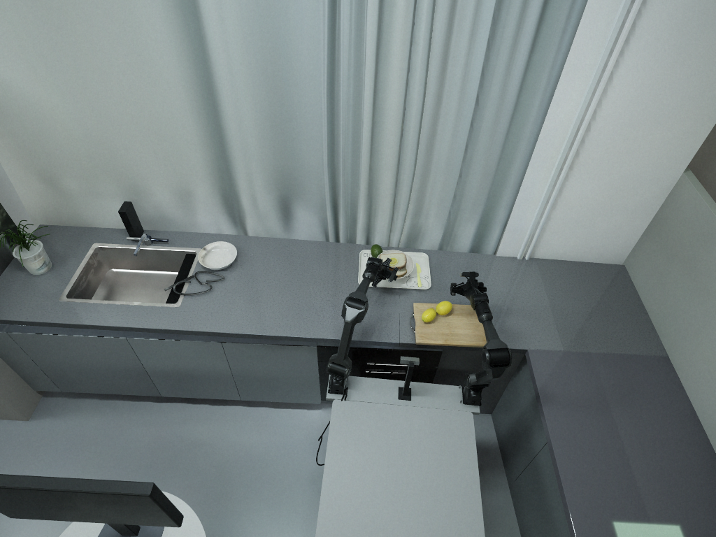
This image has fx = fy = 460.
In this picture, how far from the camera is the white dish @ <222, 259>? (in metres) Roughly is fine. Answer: 2.4 m from the camera.
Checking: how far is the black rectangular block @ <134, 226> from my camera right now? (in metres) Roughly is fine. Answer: 2.4 m.
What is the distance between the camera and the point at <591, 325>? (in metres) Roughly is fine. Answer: Maybe 2.2 m.
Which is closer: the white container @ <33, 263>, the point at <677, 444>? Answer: The point at <677, 444>.
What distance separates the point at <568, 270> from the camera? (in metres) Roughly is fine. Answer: Around 2.4 m.
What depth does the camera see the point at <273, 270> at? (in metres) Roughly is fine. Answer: 2.4 m.
